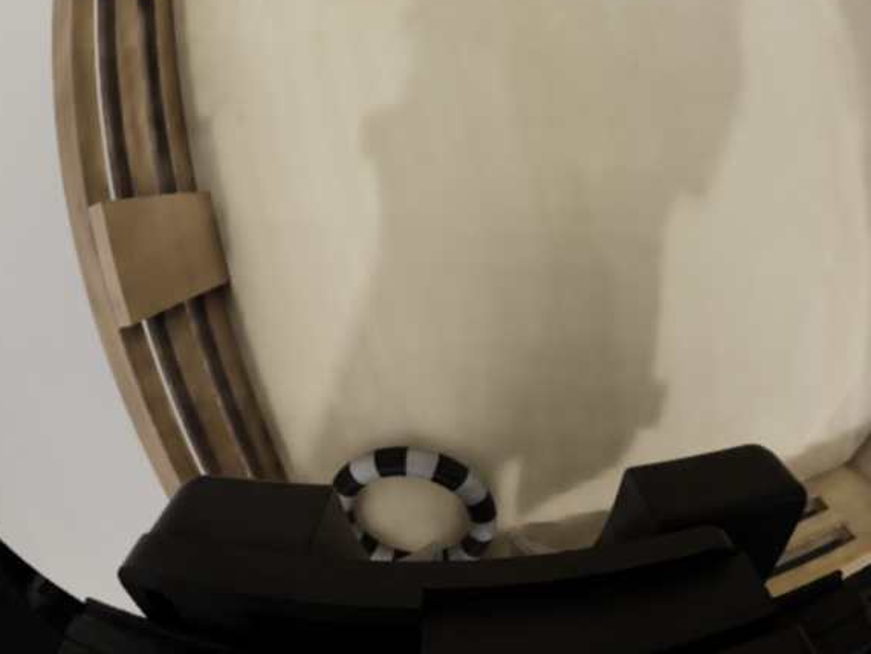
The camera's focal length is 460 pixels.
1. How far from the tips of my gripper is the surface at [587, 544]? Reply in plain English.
Looks like 4.8 cm.
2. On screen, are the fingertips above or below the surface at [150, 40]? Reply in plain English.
In the photo, the fingertips are below the surface at [150, 40].
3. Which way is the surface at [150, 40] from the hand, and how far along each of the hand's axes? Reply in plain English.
That's 10.5 cm to the left, 16.8 cm up and 2.5 cm forward.
